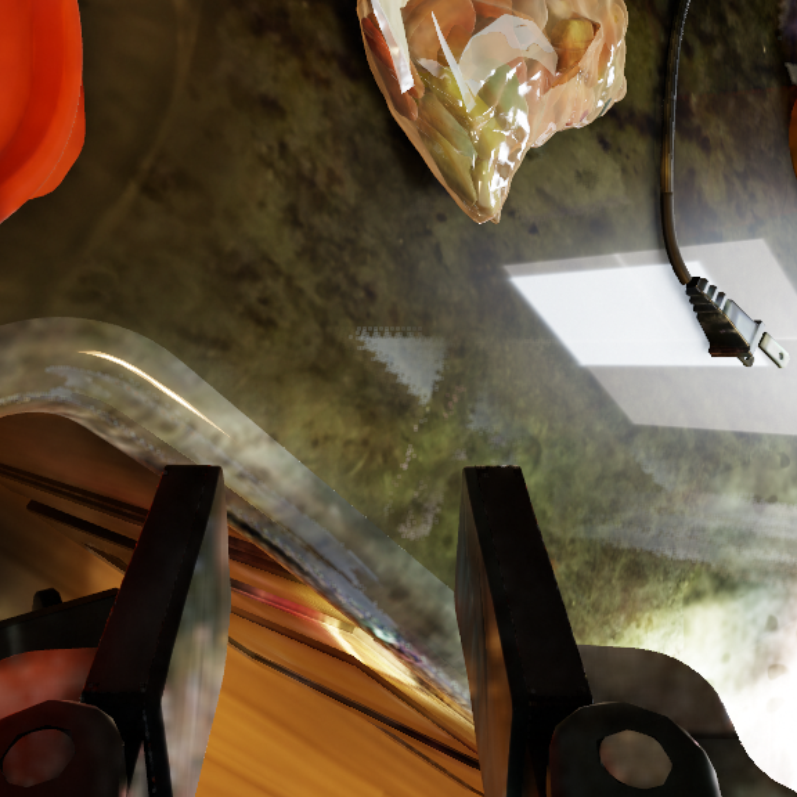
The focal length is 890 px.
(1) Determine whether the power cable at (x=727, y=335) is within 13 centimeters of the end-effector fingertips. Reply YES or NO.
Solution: NO
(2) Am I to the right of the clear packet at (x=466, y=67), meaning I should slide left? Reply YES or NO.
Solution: NO
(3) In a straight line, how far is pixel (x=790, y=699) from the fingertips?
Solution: 38.4 centimeters
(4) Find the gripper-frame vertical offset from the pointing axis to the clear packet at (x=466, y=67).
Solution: 3.7 centimeters up
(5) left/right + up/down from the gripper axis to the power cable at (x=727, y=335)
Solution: 14.8 centimeters right and 7.5 centimeters down
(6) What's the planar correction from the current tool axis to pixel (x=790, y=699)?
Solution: 19.9 centimeters right and 24.9 centimeters down
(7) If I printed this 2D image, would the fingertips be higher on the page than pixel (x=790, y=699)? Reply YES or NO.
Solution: YES
